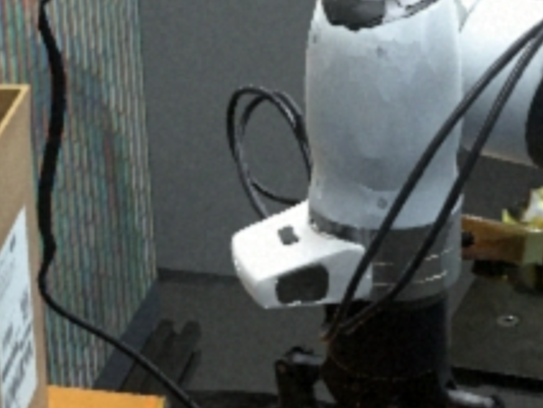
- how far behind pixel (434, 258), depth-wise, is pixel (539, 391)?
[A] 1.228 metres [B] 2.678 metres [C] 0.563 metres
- C
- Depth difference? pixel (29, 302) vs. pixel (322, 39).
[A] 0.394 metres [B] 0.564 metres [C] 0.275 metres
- A
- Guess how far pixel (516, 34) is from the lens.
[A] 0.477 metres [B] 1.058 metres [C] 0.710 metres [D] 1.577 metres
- B
